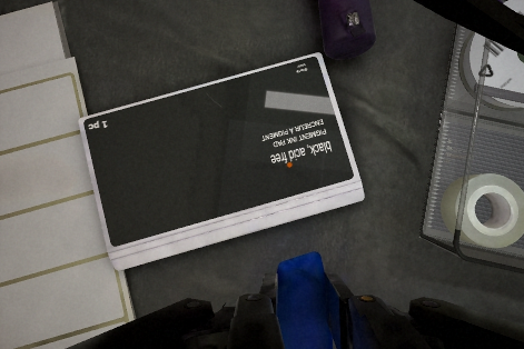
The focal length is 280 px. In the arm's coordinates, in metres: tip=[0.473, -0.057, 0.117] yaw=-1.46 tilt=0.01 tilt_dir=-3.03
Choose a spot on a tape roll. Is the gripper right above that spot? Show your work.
Tape roll: pixel (507, 213)
Spot straight below the gripper: (292, 257)
Error right in the picture ≈ 0.157 m
Error up in the picture ≈ 0.036 m
Picture right, in the arm's axes = (cos(yaw), sin(yaw)) = (cos(-1.46), sin(-1.46)) = (0.111, -0.994)
Picture up, in the arm's axes = (-sin(yaw), cos(yaw)) = (0.994, 0.111)
Move = error right × picture right + error up × picture up = 0.157 × (0.111, -0.994) + 0.036 × (0.994, 0.111) = (0.053, -0.152) m
Target = tip + move = (0.473, -0.057) + (0.053, -0.152) = (0.526, -0.209) m
Distance to move = √(0.053² + (-0.152)²) = 0.161 m
Lined up (within 0.02 m)? 0.161 ≥ 0.02, so no
